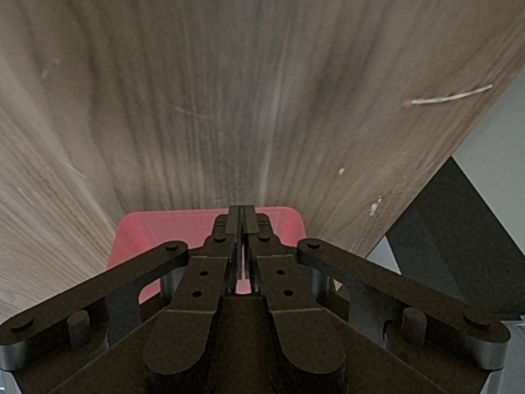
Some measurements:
Question: on the wrist cam picture how far up or down is the spot at x=419, y=178 from where the fingers aim
Round it.
Answer: up: 0.02 meters

Question: Under 0.08 meters from my fingertips to the spot at x=20, y=206?
Answer: nope

Question: Need the left-right offset of the spot at x=419, y=178 wrt the fingertips. Round it.
Answer: right: 0.10 meters

Question: How far laterally do the gripper fingers have to travel to be aligned with the spot at x=76, y=223? Round it.
Answer: left: 0.12 meters

Question: Would a 0.02 meters advance of the TCP along its approach vector fall short of the spot at x=76, y=223?
Answer: yep

Question: how much further forward from the gripper tips to the spot at x=419, y=178
Round it.
Answer: 0.02 meters

